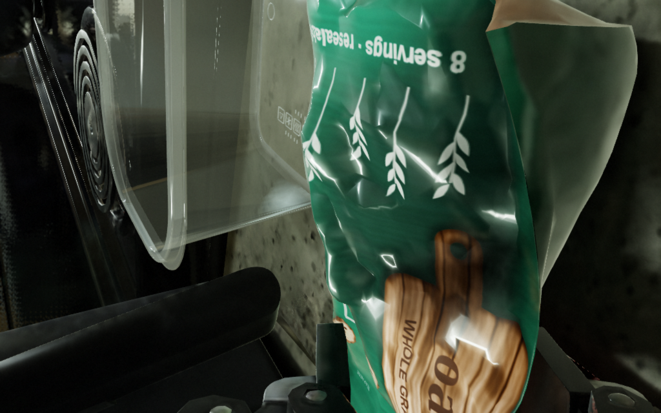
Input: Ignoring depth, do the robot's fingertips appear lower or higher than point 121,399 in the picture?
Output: Higher
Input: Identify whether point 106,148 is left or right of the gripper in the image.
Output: left
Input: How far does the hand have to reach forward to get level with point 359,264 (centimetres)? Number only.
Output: 1.5
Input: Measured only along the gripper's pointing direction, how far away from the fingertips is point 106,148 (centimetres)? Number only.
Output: 28.5
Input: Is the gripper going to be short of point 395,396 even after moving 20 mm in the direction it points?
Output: Nope
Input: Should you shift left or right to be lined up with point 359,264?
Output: left
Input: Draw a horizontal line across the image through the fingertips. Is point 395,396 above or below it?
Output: Below
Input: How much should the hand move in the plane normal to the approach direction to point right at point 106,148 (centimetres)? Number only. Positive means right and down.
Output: [-19.0, -2.6]
